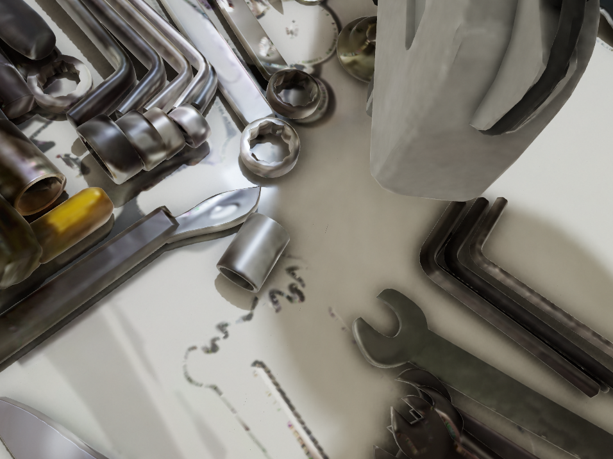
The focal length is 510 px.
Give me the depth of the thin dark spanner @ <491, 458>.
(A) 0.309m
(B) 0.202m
(B)
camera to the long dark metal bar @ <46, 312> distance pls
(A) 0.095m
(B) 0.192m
(B)
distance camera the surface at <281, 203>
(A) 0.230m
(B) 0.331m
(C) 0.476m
(A)
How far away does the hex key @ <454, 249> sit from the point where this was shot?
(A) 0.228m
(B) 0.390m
(A)
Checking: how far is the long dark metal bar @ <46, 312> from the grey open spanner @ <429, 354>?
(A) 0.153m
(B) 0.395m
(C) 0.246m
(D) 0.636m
(A)
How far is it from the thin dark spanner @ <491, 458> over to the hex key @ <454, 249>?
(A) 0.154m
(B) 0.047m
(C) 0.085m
(C)
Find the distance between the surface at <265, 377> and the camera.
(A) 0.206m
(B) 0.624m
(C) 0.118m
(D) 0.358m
(A)
